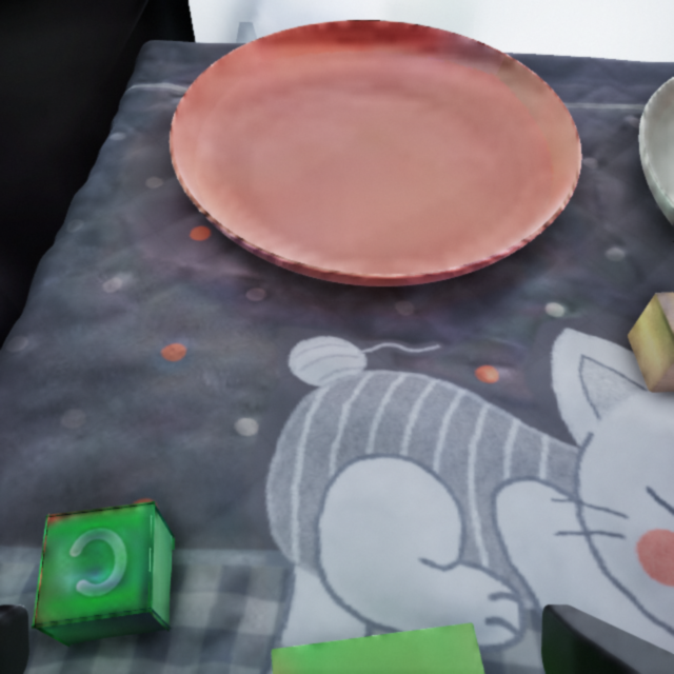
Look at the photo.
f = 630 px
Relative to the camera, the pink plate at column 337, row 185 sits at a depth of 31 cm.
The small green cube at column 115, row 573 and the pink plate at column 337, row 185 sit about 21 cm from each other.
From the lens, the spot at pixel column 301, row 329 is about 26 cm away.
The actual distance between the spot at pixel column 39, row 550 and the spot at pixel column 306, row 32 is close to 30 cm.
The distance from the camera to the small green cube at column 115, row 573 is 18 cm.
